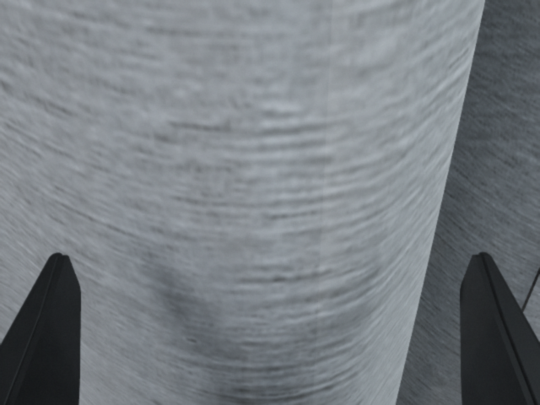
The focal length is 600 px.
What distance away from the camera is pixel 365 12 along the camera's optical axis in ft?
0.300

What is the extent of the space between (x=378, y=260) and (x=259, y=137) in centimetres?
4.8

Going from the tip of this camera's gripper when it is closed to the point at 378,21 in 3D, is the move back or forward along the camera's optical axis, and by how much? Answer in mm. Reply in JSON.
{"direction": "back", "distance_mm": 19}

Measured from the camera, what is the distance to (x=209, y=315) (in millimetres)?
134

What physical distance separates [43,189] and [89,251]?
1.7cm

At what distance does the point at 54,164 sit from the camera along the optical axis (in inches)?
5.00

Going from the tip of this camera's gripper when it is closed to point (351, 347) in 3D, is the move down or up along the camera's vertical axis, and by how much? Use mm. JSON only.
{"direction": "down", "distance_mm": 23}

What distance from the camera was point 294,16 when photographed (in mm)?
89

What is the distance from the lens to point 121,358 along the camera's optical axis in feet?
0.535

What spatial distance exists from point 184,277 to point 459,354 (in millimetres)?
249

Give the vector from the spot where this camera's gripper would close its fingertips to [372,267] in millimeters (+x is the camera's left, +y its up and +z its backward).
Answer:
(-23, -2, -21)

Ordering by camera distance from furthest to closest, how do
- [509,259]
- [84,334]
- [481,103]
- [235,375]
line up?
1. [509,259]
2. [481,103]
3. [84,334]
4. [235,375]

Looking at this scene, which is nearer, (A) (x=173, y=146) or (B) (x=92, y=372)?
(A) (x=173, y=146)

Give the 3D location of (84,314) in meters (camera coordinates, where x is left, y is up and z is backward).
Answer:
(0.050, -0.030, -0.161)

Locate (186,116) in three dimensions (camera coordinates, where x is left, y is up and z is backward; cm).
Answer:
(1.4, 1.4, -10.1)

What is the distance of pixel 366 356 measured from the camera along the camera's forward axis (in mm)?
159

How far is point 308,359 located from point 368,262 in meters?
0.031

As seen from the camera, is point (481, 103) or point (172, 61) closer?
point (172, 61)

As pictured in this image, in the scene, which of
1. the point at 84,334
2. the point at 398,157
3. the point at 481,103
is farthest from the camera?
the point at 481,103

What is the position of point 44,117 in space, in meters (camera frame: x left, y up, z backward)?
(0.045, 0.017, -0.119)

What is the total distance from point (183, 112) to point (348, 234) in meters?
0.043

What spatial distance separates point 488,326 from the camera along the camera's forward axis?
0.102 m

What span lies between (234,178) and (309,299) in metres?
0.037

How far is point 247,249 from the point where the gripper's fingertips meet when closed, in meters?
0.009

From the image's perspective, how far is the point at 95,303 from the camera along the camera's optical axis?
0.153 meters

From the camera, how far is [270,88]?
0.315ft

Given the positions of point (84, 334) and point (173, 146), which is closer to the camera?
point (173, 146)
